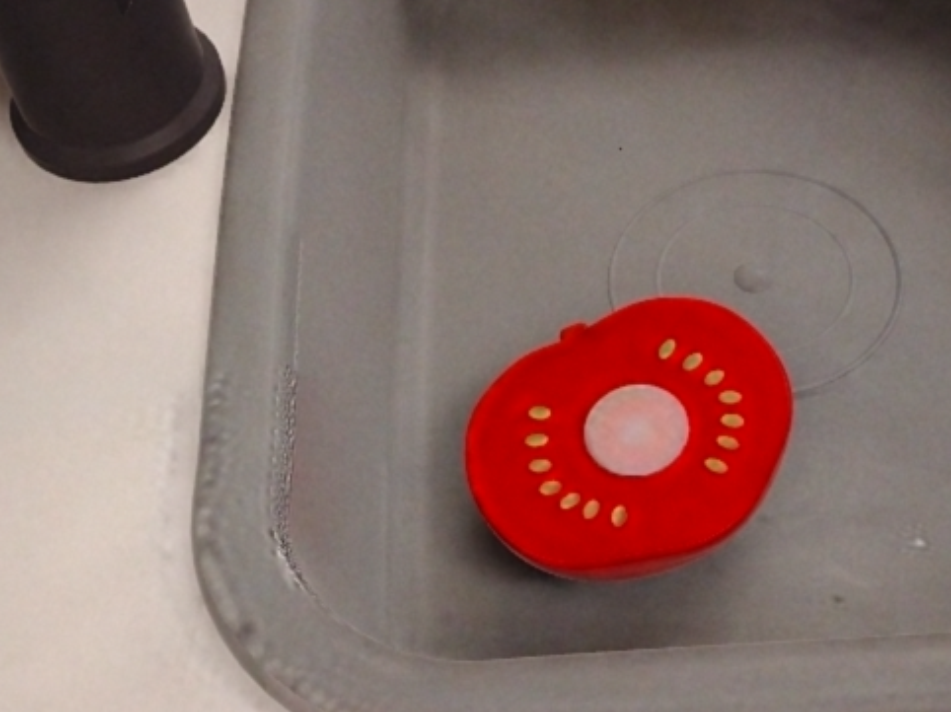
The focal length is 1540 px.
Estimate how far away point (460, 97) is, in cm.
34.5
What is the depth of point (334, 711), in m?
0.19
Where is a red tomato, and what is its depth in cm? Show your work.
Location: (567, 434)
Opposite edges: (473, 499), (791, 387)
Size in pixels = √((791 − 473)² + (499 − 387)²) = 337 px
Actual size ≈ 5.6 cm
Distance from the camera = focal length × actual size ÷ size in pixels = 1540 × 5.6 ÷ 337 = 25.6 cm
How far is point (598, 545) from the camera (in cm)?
25.0
